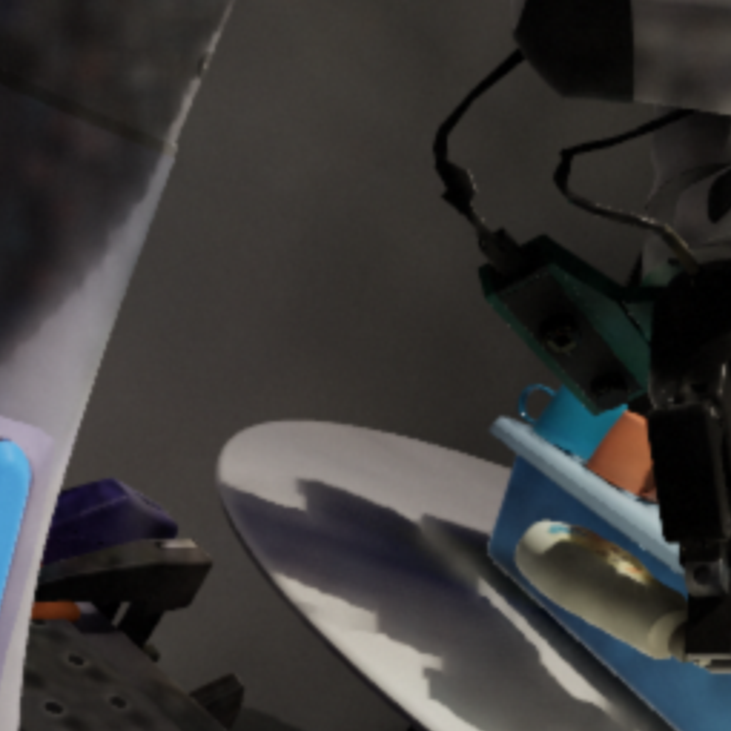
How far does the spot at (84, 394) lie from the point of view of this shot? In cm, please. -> approximately 25cm
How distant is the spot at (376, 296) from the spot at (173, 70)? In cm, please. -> approximately 126cm
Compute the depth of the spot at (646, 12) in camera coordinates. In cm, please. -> approximately 50cm
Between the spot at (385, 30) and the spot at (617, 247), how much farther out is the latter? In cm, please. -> approximately 36cm
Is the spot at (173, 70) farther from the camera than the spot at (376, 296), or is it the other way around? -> the spot at (376, 296)
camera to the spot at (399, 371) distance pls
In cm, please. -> approximately 156cm
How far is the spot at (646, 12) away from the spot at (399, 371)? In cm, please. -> approximately 107cm
